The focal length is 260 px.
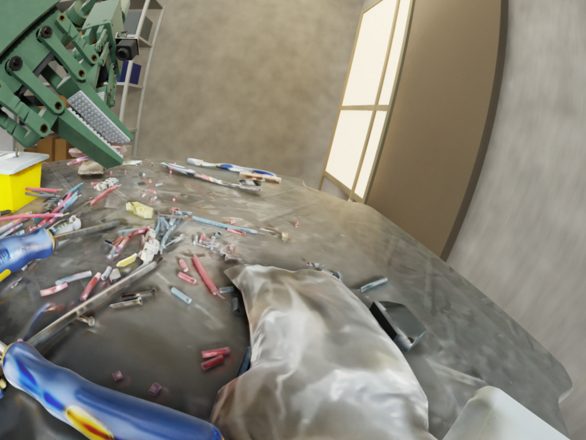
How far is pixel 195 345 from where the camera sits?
11.7cm

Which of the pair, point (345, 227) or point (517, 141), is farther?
point (517, 141)

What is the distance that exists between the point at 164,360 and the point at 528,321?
0.949m

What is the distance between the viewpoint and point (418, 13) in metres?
1.135

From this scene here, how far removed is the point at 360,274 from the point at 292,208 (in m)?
0.158

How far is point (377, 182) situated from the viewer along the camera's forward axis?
153.5 centimetres

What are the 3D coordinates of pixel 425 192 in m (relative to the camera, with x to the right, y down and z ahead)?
(0.606, -0.123, 1.105)

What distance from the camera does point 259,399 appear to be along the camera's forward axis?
79 millimetres

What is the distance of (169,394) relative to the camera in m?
0.087

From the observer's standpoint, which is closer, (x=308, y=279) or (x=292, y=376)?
(x=292, y=376)

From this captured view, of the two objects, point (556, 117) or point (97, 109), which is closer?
point (97, 109)

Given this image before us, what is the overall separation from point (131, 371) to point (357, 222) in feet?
1.081

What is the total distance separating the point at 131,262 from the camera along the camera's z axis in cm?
16.2

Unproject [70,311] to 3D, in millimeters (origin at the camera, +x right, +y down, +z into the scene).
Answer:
(-111, 46, 94)

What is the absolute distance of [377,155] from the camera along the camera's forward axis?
1.534 metres

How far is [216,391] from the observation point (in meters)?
0.096

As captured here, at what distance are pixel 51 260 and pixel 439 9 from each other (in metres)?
1.727
